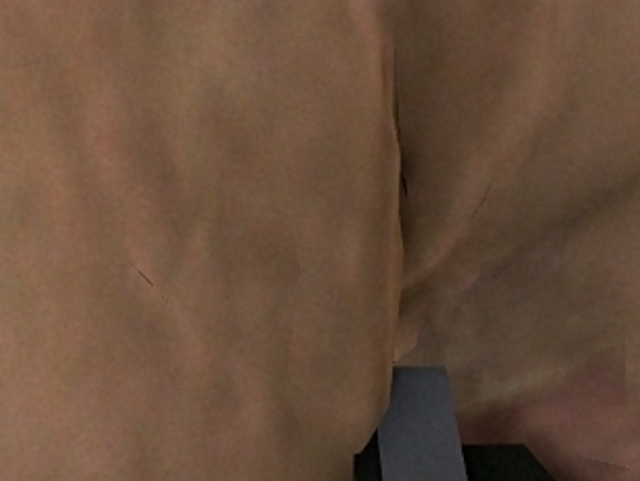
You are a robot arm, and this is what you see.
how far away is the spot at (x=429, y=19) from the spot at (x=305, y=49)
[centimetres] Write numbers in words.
One centimetre.
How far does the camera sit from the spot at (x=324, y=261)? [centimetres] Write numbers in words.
Eight centimetres.
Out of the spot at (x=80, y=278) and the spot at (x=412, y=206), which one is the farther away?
The spot at (x=412, y=206).
